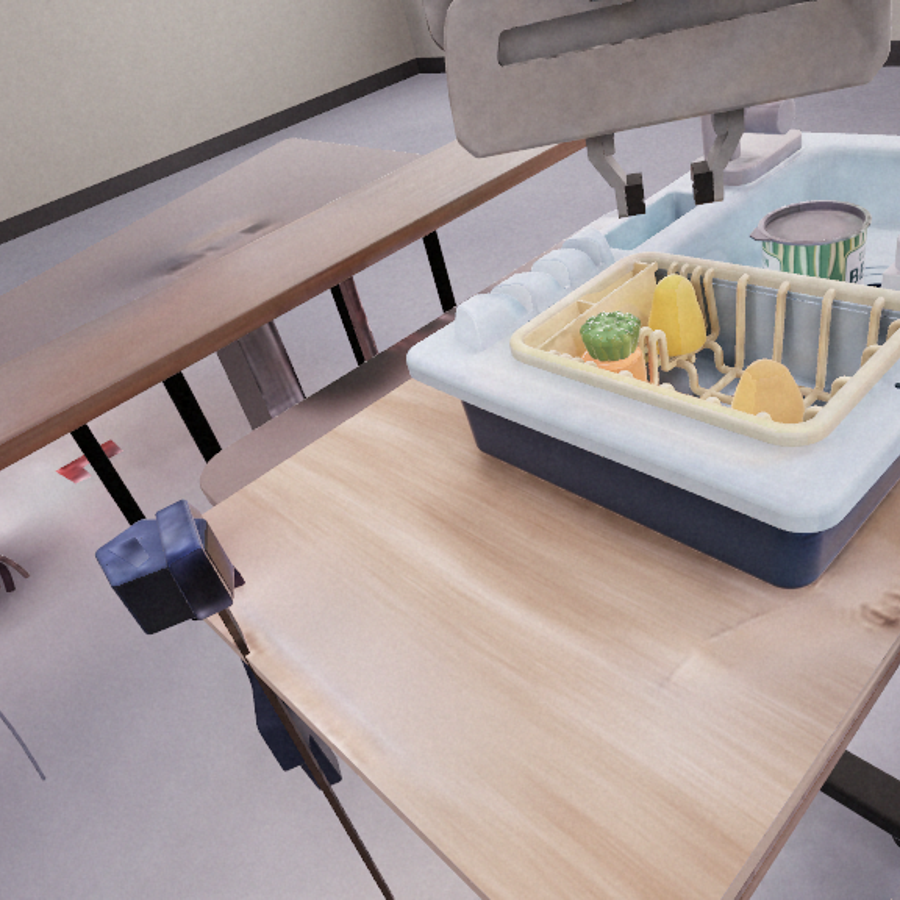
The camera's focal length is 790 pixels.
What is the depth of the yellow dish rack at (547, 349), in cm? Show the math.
Actual size ≈ 18.6 cm
Edge pixels: (534, 317), (882, 375)
Apparent size = sqrt((882 - 534)^2 + (375 - 317)^2) = 353 px
Depth = focal length * actual size / apparent size = 790 * 18.6 / 353 = 41.6 cm
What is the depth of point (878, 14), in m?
0.338
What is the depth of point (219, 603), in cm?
38.2
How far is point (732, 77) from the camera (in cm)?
36.1
